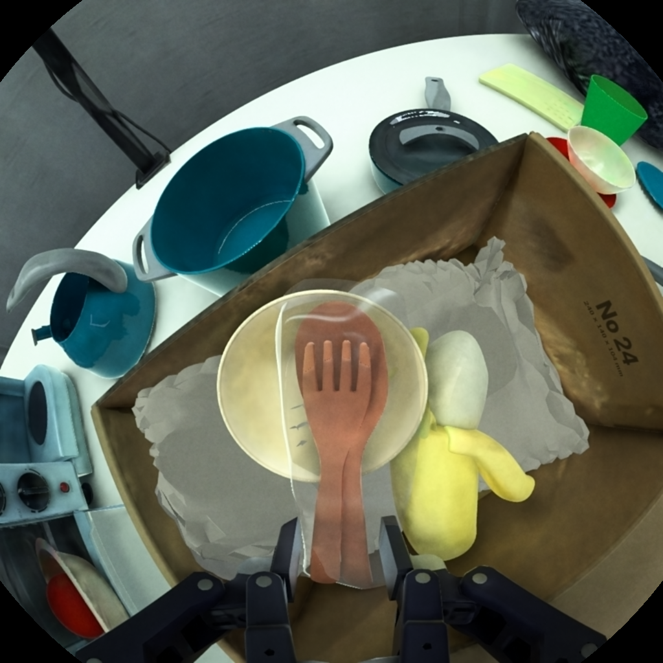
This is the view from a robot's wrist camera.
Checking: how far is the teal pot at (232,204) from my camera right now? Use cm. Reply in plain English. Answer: From the lens, the teal pot at (232,204) is about 22.4 cm away.
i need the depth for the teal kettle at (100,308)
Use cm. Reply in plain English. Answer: Along the camera's viewing axis, the teal kettle at (100,308) is 18.4 cm out.
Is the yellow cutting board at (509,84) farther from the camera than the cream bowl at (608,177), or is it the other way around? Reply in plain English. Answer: Comparing the yellow cutting board at (509,84) with the cream bowl at (608,177), the object at greater depth is the yellow cutting board.
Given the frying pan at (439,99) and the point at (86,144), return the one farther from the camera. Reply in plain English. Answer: Given the frying pan at (439,99) and the point at (86,144), the farther one from the lens is the point at (86,144).
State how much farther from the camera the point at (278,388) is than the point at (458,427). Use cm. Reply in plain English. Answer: The extra depth of the point at (278,388) over the point at (458,427) is 2.7 cm.
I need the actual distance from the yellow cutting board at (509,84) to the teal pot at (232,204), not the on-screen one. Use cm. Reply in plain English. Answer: Going straight from the yellow cutting board at (509,84) to the teal pot at (232,204) covers 37.6 cm.
